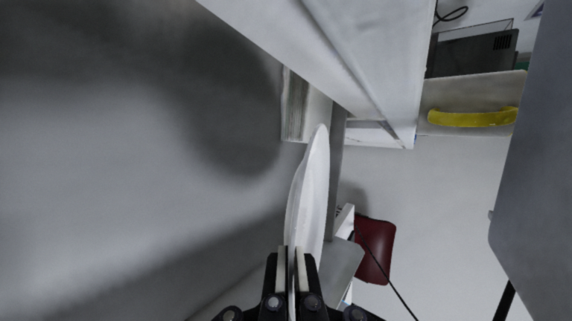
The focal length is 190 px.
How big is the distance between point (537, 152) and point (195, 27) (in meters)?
0.248

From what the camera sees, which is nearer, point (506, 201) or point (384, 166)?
point (506, 201)

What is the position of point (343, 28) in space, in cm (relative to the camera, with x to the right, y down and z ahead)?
(2.5, -5.6, 8.0)

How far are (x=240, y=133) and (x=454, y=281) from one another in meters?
1.794

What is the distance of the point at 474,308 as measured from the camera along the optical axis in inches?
48.09

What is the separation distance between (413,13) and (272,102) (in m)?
0.249

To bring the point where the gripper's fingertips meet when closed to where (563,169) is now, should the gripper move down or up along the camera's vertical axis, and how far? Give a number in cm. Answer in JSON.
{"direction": "up", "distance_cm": 6.8}

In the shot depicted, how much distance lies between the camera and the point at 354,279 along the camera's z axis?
163.9 centimetres

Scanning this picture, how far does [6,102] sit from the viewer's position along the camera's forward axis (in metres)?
0.108

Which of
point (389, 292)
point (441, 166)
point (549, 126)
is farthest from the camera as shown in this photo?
point (389, 292)

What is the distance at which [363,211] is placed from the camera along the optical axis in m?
1.592

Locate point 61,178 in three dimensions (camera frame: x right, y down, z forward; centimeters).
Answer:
(-15.4, 1.3, 12.9)

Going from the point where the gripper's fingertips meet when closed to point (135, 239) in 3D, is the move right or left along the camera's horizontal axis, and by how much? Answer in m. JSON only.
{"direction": "left", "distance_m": 0.138}

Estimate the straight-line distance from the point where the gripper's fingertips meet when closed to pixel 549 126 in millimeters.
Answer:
137

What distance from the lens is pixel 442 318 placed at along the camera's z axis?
1.313 metres

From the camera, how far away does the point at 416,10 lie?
67 millimetres

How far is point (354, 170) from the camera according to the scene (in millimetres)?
1627

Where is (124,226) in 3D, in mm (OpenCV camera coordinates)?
(-139, 56, 161)

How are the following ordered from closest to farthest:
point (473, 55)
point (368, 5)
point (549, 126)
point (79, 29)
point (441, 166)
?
point (549, 126)
point (368, 5)
point (79, 29)
point (473, 55)
point (441, 166)

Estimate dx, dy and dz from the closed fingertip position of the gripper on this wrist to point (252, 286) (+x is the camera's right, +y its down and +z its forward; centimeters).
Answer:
(-5.2, 11.9, 14.7)

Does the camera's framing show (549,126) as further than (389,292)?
No

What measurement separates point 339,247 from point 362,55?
0.403m

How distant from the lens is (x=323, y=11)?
7.1 cm

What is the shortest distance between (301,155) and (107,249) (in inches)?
12.56

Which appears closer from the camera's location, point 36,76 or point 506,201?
point 506,201

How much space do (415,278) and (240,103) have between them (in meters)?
1.806

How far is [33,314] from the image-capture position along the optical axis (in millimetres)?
125
